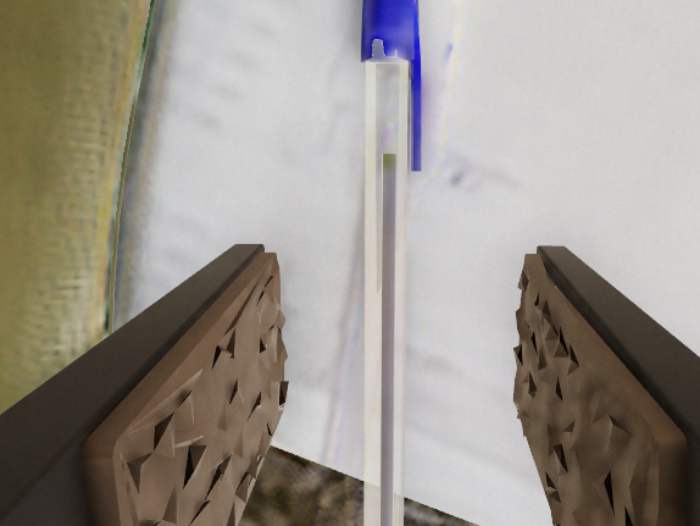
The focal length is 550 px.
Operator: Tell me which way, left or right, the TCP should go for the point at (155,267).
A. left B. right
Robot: A
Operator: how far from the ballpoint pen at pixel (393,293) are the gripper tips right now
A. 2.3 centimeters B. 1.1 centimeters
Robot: A
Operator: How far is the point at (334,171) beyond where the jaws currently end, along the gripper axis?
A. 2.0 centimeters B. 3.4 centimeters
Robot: B
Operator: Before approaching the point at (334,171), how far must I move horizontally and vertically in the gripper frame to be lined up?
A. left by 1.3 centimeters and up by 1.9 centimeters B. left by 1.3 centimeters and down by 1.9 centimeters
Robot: A
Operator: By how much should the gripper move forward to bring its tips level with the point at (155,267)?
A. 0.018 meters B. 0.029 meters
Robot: B
